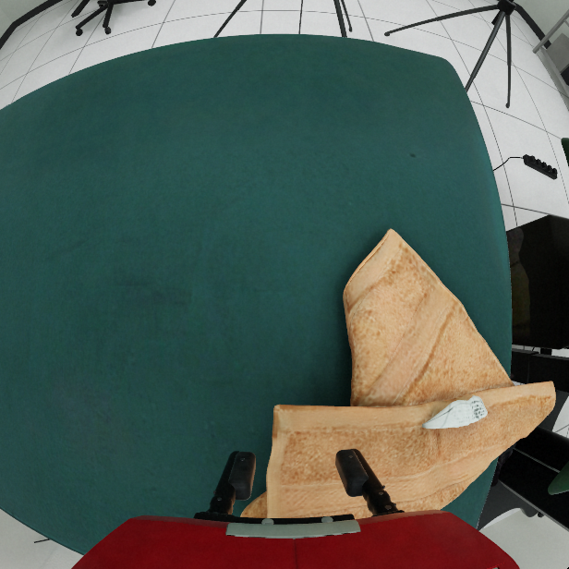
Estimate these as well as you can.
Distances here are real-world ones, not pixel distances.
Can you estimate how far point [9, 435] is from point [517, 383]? About 1627 millimeters
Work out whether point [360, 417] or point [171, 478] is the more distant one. Point [171, 478]
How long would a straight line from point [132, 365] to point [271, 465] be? About 145 millimeters
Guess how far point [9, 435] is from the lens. About 200 millimeters
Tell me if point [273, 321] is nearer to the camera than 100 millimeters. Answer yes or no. No
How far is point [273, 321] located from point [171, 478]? About 182 millimeters
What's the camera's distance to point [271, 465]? About 153 millimeters
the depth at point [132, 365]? About 215 millimeters
